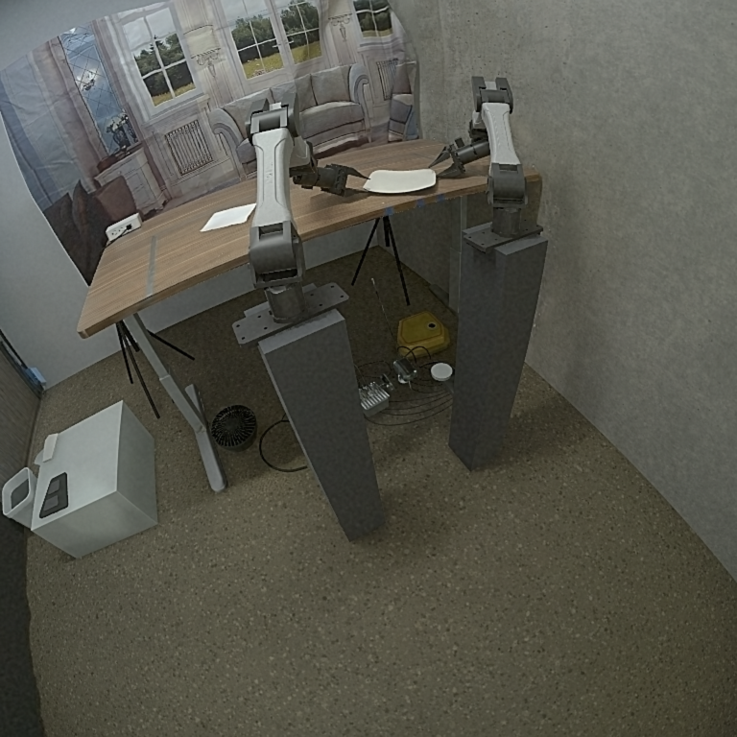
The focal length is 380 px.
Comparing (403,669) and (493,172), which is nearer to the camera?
(493,172)

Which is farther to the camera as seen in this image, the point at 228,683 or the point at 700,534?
the point at 700,534

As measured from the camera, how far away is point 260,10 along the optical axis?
35.10 inches

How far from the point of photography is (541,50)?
79.7 cm

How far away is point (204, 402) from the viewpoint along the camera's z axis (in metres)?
1.704

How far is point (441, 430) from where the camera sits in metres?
1.454

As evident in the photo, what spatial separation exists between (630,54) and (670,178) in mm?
363

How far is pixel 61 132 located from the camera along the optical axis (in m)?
0.847

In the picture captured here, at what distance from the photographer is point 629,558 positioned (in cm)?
95.7

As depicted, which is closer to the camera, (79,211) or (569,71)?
(569,71)

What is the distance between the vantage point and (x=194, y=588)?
3.510 ft

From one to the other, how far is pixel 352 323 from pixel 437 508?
109.9 centimetres

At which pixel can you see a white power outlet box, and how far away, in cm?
(135, 220), 115.2 cm

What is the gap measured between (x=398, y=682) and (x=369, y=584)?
0.337m

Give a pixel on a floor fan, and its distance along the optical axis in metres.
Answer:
(241, 435), 1.446 metres

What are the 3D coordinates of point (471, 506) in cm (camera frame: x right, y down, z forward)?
(35.7, 47.7, 121.2)

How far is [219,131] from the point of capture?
1.171 m

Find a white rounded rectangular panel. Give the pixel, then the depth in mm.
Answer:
(398,185), 1036 mm

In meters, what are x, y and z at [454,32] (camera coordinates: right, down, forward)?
(0.337, -1.321, 1.033)

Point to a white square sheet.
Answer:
[234, 216]

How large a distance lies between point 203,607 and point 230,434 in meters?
0.698
